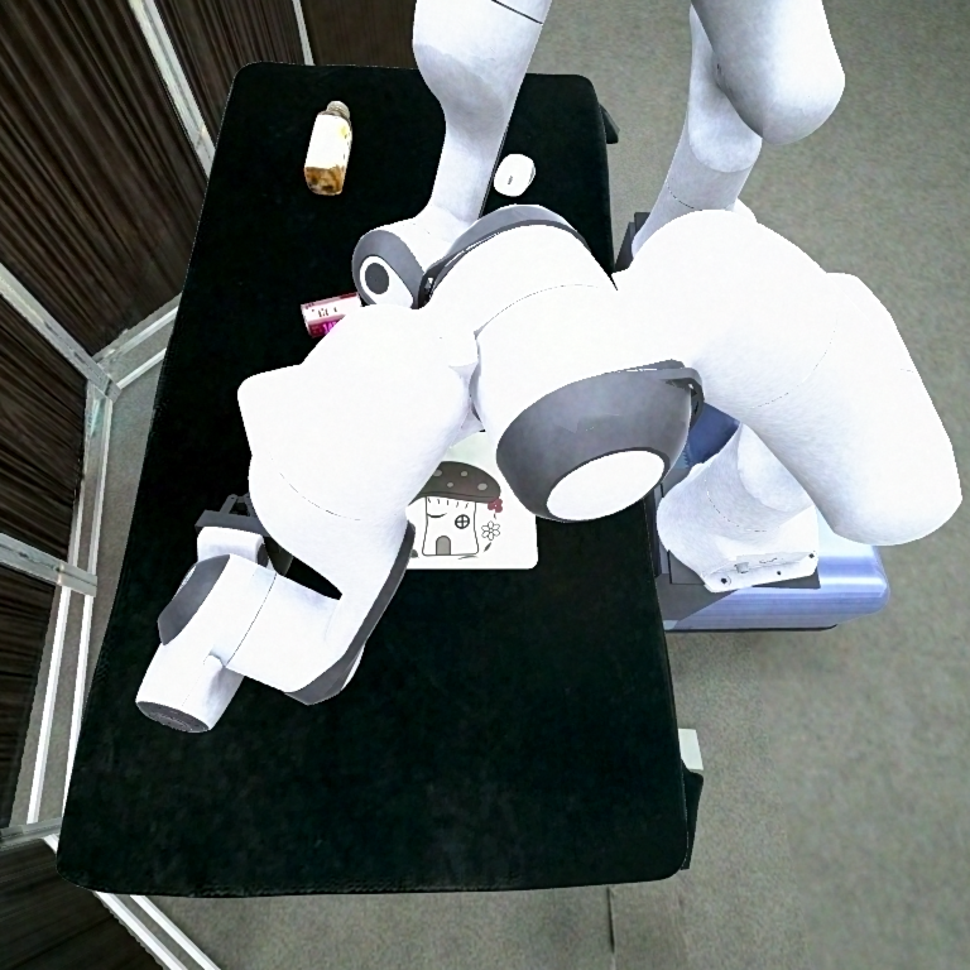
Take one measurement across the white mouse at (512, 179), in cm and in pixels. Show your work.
Physical size ≈ 7.8 cm
Edges: (505, 194), (524, 156)
Size in the image = √((524 - 505)² + (194 - 156)²) = 42 px
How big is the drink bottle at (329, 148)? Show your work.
Physical size ≈ 15.8 cm
Edges: (319, 194), (338, 109)
Size in the image = √((338 - 319)² + (194 - 109)²) = 87 px
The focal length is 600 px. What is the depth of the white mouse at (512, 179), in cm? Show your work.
Distance = focal length · physical size / size in the image = 600 · 7.8 / 42 = 111.4 cm
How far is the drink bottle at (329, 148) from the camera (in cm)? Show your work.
Distance = focal length · physical size / size in the image = 600 · 15.8 / 87 = 109.0 cm
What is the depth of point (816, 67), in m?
0.65
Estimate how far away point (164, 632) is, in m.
0.55
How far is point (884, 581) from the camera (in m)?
1.18
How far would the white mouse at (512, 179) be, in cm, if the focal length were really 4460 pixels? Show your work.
Distance = focal length · physical size / size in the image = 4460 · 7.8 / 42 = 828.3 cm
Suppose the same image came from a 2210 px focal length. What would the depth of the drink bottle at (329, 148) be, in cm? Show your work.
Distance = focal length · physical size / size in the image = 2210 · 15.8 / 87 = 401.4 cm
